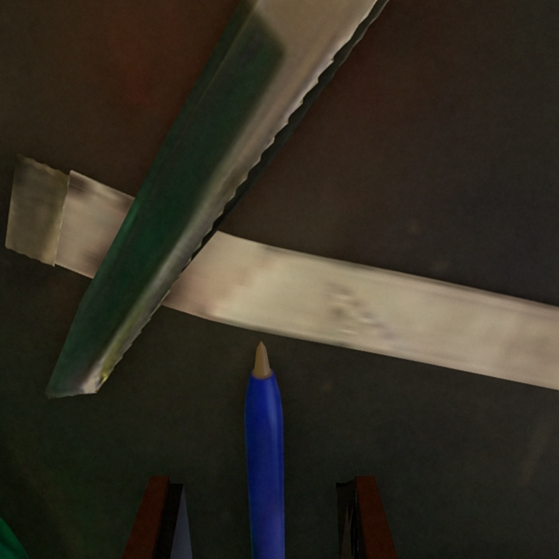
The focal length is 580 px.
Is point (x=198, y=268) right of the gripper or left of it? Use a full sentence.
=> Measured against the claw, point (x=198, y=268) lies left.
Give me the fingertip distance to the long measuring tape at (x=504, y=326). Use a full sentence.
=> The gap from the gripper tips to the long measuring tape at (x=504, y=326) is around 0.067 m.
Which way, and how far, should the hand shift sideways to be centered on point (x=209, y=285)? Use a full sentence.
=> The left-right offset of point (x=209, y=285) with respect to the end effector is 0.010 m left.
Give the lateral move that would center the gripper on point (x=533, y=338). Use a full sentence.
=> The side offset from the fingertips to point (x=533, y=338) works out to 0.055 m right.
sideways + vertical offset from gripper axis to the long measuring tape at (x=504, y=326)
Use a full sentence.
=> In the gripper's frame, pointing the fingers straight at the long measuring tape at (x=504, y=326) calls for a shift of 0.048 m right and 0.046 m up.
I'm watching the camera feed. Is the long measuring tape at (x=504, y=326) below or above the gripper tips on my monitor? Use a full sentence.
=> The long measuring tape at (x=504, y=326) appears above the gripper tips in the picture.
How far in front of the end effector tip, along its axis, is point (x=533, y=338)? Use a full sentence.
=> The forward offset of point (x=533, y=338) from the gripper's fingertips along the gripper's axis is 0.009 m.
